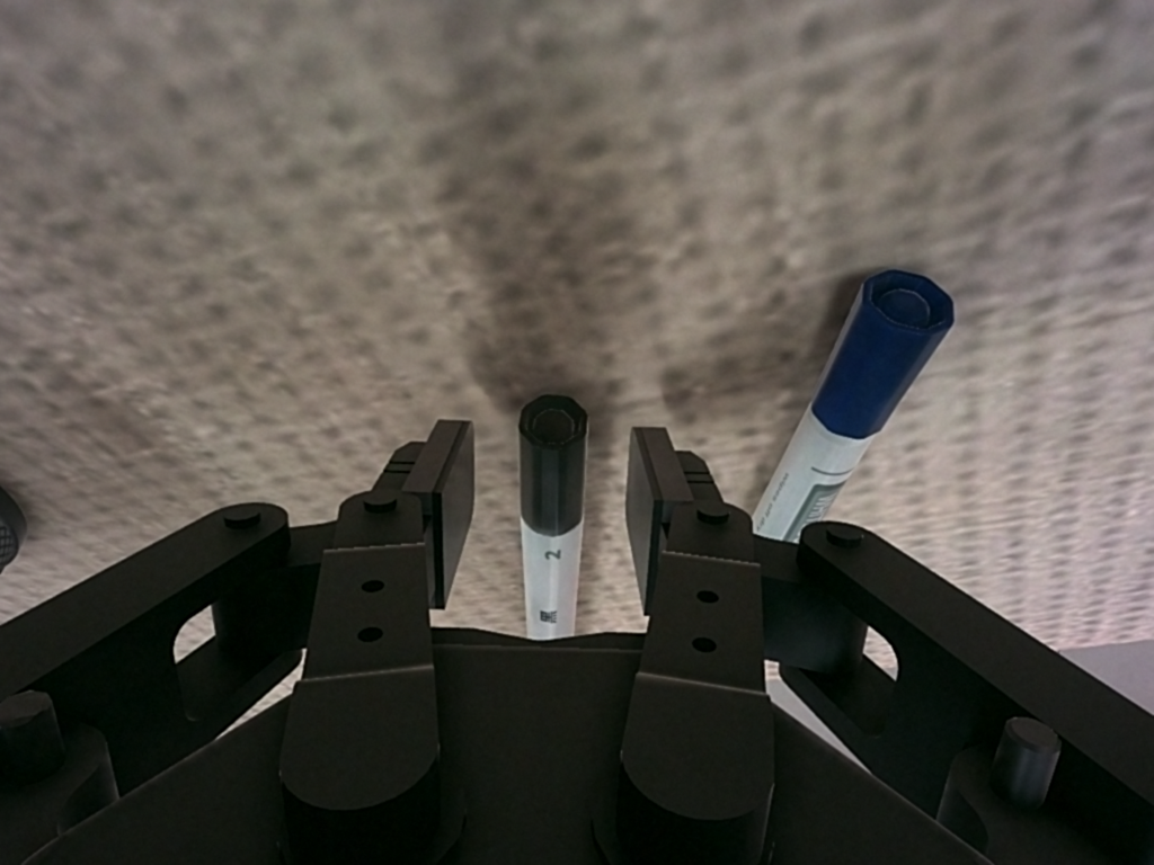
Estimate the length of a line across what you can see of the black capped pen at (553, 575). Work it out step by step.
Real size ≈ 1.5 cm
Opposite edges: (524, 577), (579, 574)
Size in the image = √((579 − 524)² + (577 − 574)²) = 55 px
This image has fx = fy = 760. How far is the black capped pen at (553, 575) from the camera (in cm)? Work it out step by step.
Depth = focal length × real size ÷ size in the image = 760 × 1.5 ÷ 55 = 20.7 cm
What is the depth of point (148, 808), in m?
0.064
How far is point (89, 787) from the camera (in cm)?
7.5
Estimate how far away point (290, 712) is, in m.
0.063
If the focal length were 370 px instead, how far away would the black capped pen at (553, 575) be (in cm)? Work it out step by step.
Depth = focal length × real size ÷ size in the image = 370 × 1.5 ÷ 55 = 10.1 cm
